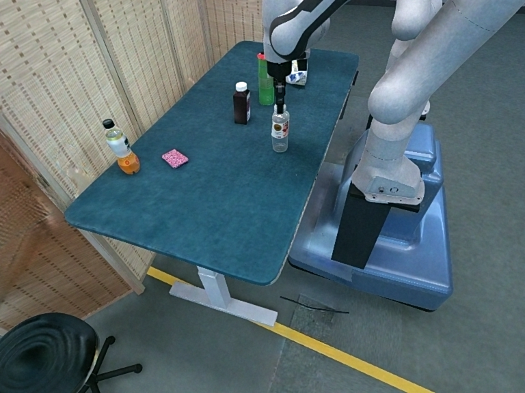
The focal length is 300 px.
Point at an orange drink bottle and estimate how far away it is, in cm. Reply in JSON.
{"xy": [122, 151], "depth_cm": 98.3}
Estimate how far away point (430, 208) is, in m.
1.456
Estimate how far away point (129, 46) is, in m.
1.210
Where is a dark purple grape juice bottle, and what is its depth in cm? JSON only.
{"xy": [240, 108], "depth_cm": 117.6}
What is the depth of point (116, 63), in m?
1.140
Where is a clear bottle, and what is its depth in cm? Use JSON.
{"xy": [278, 121], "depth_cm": 100.1}
